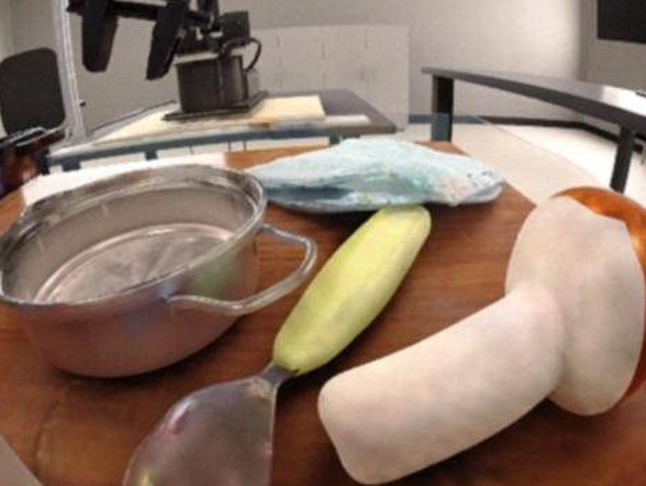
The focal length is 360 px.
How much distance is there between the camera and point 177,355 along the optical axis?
85 mm

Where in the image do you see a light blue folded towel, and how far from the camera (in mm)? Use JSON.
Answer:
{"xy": [394, 175], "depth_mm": 131}

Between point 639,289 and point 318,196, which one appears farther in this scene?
point 318,196

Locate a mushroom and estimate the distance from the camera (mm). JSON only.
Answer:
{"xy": [579, 284], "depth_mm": 51}

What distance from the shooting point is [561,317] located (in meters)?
0.053

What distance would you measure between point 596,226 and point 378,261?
0.202 feet

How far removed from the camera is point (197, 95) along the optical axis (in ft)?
1.302

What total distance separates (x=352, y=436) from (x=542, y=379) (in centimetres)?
3.3

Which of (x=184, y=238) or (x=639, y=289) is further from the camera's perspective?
(x=184, y=238)

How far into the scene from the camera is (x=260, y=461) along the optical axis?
0.055 meters

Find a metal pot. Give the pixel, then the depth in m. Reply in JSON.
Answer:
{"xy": [71, 291], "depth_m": 0.114}

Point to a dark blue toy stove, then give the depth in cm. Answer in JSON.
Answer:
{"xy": [4, 168], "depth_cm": 23.3}

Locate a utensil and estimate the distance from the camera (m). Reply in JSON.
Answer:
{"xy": [218, 446], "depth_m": 0.056}

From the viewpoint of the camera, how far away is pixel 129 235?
149 mm

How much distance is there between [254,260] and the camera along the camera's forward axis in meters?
0.109

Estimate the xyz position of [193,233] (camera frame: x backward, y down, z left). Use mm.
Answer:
(-152, -4, 57)

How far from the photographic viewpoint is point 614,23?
1.930ft

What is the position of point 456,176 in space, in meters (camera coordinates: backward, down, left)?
(-0.137, -0.026, -0.054)

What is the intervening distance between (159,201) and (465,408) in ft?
0.474

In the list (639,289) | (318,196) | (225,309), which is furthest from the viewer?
(318,196)

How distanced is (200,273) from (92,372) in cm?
4.2

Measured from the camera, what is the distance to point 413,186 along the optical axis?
0.421ft
